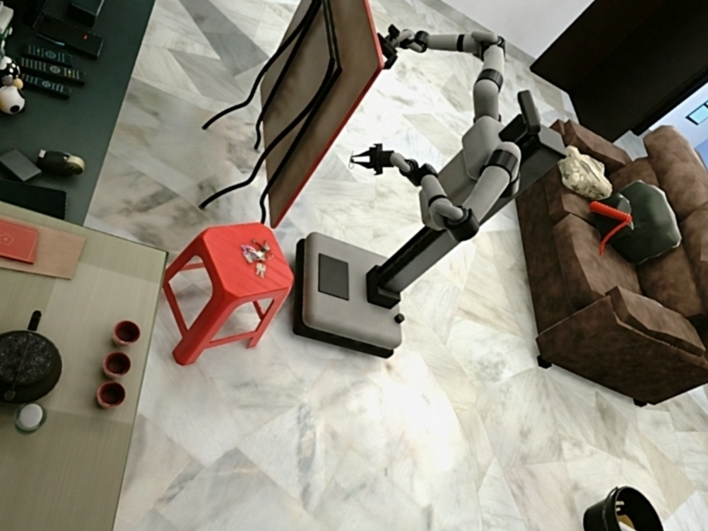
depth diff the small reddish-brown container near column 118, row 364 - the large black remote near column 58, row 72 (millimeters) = -699
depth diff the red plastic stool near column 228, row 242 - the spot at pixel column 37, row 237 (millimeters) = 856
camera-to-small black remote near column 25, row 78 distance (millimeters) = 1693
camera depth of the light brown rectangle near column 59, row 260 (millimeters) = 1122
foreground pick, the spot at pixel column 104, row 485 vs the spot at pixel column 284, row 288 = spot at pixel column 104, row 485
